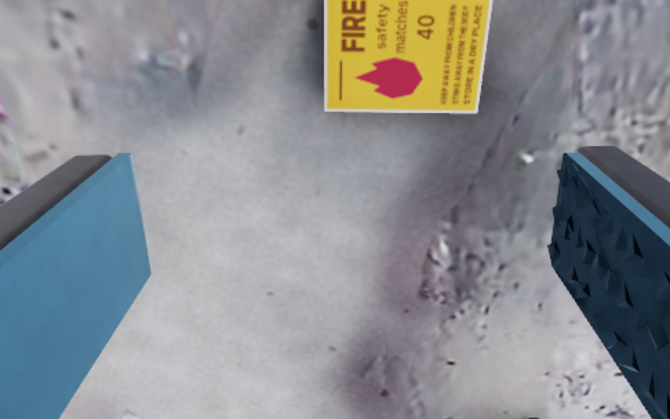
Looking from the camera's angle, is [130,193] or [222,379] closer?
[130,193]

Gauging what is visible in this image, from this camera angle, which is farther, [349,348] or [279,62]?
[349,348]

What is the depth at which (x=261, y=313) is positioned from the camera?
25.8 cm

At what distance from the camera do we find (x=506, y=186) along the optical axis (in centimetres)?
22.6

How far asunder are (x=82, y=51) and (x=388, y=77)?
99 millimetres

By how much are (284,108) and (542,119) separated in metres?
0.089

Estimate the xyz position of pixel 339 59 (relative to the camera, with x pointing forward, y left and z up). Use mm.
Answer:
(185, -2, 45)

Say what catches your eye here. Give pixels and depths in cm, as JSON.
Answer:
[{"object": "yellow matchbox", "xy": [396, 25], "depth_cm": 18.0}]

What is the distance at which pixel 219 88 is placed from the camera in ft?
0.679

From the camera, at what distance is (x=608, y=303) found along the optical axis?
73mm

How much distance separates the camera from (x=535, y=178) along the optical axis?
0.734ft

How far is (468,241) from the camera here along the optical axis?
0.239 metres

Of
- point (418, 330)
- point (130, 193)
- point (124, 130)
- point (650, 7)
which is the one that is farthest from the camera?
point (418, 330)

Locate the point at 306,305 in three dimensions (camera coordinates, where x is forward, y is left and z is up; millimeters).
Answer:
(256, 12, -40)

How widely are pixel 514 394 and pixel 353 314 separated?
0.090 m

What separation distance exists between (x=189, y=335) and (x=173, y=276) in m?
0.032

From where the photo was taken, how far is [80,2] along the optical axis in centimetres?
19.3

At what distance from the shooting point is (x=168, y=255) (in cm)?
24.3
